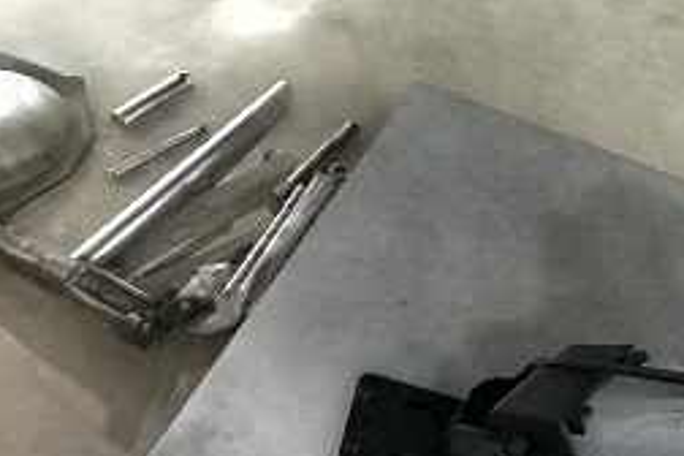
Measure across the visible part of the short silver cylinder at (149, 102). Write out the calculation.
Actual size ~ 11.1 cm
Edge pixels: (114, 124), (189, 78)
Size in pixels = sqrt((189 - 114)**2 + (124 - 78)**2) = 88 px
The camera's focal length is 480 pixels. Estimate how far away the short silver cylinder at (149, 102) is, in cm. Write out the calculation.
Depth = focal length * actual size / size in pixels = 480 * 11.1 / 88 = 60.5 cm
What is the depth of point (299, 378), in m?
0.379
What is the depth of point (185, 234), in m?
0.480
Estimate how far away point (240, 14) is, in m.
0.797
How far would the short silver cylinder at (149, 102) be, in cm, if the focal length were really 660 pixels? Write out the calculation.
Depth = focal length * actual size / size in pixels = 660 * 11.1 / 88 = 83.2 cm
